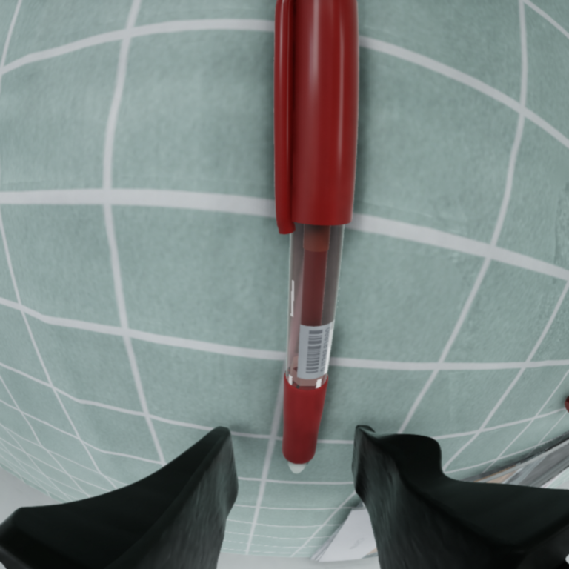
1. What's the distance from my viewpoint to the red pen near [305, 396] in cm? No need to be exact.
6cm
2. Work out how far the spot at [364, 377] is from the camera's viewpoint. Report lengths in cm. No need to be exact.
8cm
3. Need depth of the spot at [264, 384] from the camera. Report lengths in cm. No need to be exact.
8cm
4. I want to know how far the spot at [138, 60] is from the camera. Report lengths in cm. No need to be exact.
4cm
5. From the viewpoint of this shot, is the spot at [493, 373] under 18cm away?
yep
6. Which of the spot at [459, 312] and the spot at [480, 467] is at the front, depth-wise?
the spot at [459, 312]
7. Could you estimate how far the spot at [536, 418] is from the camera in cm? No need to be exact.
10cm
